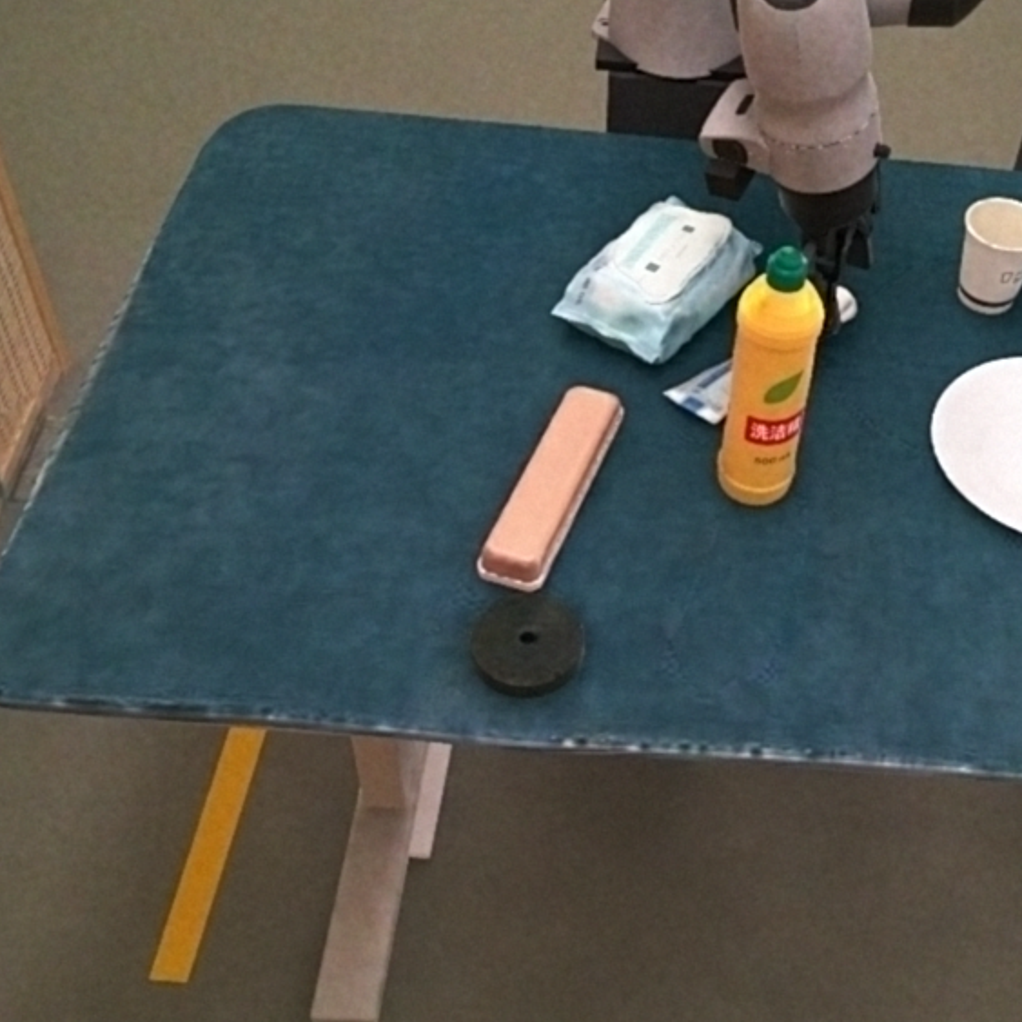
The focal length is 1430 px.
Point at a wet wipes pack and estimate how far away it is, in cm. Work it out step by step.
Pixel: (659, 278)
Endpoints: (617, 238), (700, 326)
Span in the image = √((700 - 617)² + (326 - 238)²) = 121 px
True span ≈ 10.6 cm
Distance from the camera = focal length × true span / span in the image = 1430 × 10.6 / 121 = 125.3 cm
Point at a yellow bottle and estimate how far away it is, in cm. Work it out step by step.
Pixel: (777, 391)
Endpoints: (731, 385), (805, 396)
Span in the image = √((805 - 731)² + (396 - 385)²) = 75 px
True span ≈ 5.6 cm
Distance from the camera = focal length × true span / span in the image = 1430 × 5.6 / 75 = 106.8 cm
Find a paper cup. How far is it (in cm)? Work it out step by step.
Pixel: (1002, 224)
Endpoints: (997, 313), (1009, 200)
Span in the image = √((1009 - 997)² + (313 - 200)²) = 114 px
True span ≈ 10.4 cm
Distance from the camera = focal length × true span / span in the image = 1430 × 10.4 / 114 = 130.5 cm
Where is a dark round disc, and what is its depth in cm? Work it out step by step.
Pixel: (505, 636)
Endpoints: (470, 645), (584, 645)
Span in the image = 584 - 470 = 114 px
True span ≈ 8.0 cm
Distance from the camera = focal length × true span / span in the image = 1430 × 8.0 / 114 = 100.4 cm
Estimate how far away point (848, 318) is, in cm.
128.8
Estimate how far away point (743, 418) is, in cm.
107.7
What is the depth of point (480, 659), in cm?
100.3
